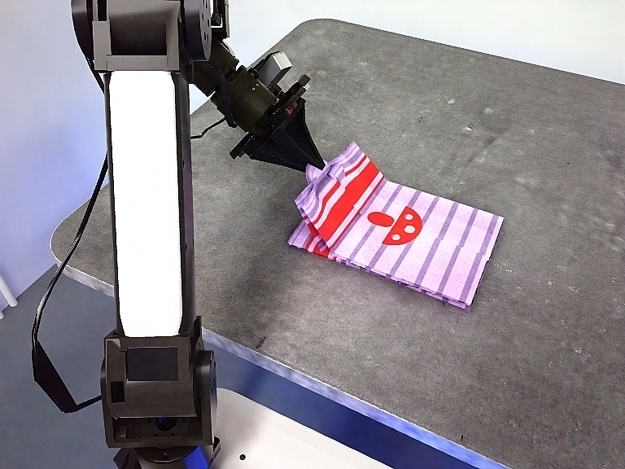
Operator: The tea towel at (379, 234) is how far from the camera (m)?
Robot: 0.68 m
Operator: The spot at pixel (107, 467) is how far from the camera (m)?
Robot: 1.24 m
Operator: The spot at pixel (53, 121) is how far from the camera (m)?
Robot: 1.49 m
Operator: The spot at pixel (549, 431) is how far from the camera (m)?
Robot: 0.52 m
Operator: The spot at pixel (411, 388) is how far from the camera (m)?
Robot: 0.55 m
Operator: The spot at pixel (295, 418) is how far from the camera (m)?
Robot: 1.32 m
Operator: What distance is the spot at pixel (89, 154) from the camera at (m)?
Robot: 1.64 m
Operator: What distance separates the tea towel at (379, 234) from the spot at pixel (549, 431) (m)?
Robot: 0.28 m
